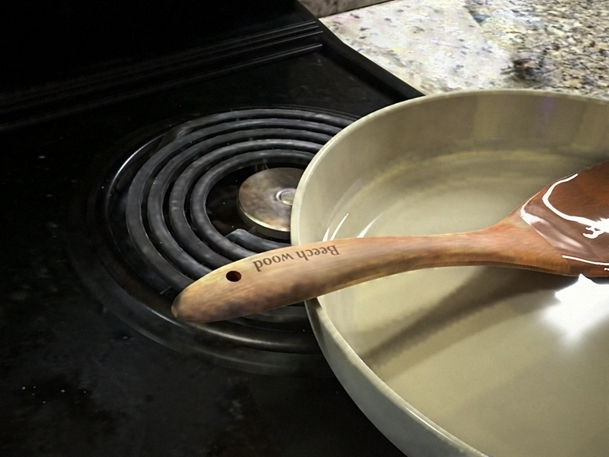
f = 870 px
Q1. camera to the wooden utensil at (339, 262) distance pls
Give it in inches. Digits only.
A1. 13

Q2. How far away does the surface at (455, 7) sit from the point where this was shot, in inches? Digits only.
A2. 35

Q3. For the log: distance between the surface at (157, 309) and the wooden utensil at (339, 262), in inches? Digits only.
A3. 4

